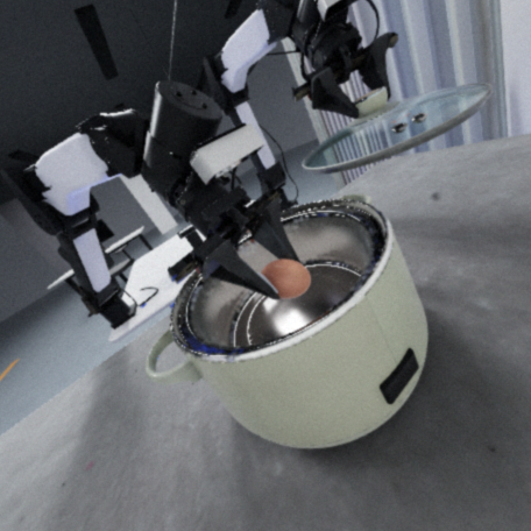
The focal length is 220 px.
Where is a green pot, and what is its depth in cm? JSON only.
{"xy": [363, 345], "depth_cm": 13.7}
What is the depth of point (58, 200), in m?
0.35
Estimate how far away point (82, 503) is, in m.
0.25
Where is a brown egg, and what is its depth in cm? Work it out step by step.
Position in the image: (294, 276)
Endpoints: (275, 260), (302, 294)
Span in the image = √((302 − 275)² + (294 − 260)²) = 43 px
Physical span ≈ 4.3 cm
Depth = focal length × physical span / span in the image = 220 × 4.3 / 43 = 22.0 cm
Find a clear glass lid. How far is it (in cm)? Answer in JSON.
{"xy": [374, 127], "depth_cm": 27.9}
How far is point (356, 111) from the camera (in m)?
0.31
